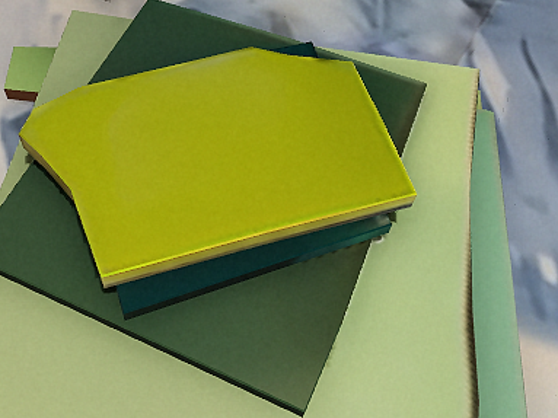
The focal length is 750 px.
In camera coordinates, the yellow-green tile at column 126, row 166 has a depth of 0.14 metres.
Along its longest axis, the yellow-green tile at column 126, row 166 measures 0.06 metres.
